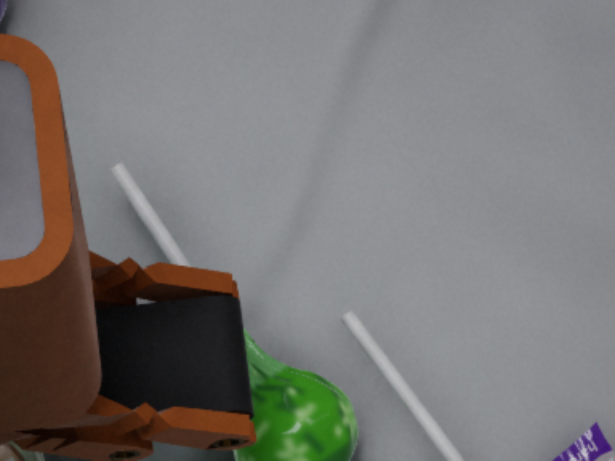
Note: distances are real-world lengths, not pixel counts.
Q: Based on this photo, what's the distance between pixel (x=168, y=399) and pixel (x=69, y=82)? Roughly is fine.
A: Around 13 centimeters, point to point.
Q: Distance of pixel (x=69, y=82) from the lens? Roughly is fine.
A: I'd say 71 centimeters.
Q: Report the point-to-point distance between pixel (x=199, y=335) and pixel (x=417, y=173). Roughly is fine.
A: Around 12 centimeters.
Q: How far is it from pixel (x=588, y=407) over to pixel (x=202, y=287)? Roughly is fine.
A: The distance is about 12 centimeters.
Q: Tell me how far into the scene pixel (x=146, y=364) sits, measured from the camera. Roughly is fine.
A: Roughly 60 centimeters.
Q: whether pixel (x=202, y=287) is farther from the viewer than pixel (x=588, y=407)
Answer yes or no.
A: No.
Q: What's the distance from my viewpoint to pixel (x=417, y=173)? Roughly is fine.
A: The depth is 70 centimeters.
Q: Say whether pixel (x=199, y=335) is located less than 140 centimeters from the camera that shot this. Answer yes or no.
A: Yes.
